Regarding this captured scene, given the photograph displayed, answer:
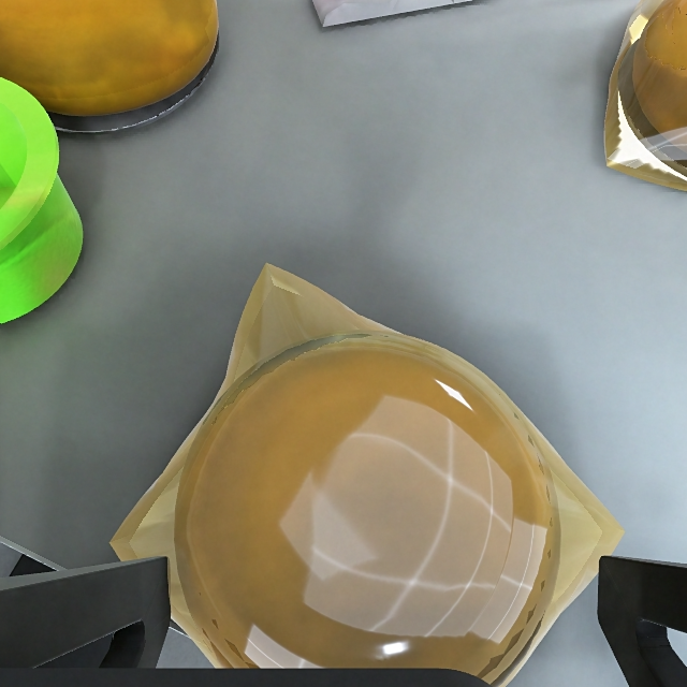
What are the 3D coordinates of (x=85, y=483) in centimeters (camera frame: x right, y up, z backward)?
(-6.8, -3.7, -14.3)

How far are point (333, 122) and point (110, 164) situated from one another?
79 mm

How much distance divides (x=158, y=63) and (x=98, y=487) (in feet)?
0.434

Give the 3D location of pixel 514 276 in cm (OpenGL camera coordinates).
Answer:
(5.4, 2.1, -16.9)

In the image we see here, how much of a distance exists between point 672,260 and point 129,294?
0.560ft

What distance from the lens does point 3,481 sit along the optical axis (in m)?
0.143

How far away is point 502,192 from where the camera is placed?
18.3 centimetres

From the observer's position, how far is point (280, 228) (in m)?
0.177

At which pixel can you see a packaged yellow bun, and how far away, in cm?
(397, 532), 10.2 cm

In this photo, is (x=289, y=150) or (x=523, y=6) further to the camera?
(x=523, y=6)

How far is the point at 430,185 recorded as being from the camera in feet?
0.604

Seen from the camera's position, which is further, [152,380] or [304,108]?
[304,108]

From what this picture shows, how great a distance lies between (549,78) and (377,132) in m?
0.071

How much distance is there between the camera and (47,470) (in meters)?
0.144

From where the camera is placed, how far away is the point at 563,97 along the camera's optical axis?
0.201 meters

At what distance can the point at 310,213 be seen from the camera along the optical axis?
0.587ft

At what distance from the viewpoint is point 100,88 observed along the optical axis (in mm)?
173
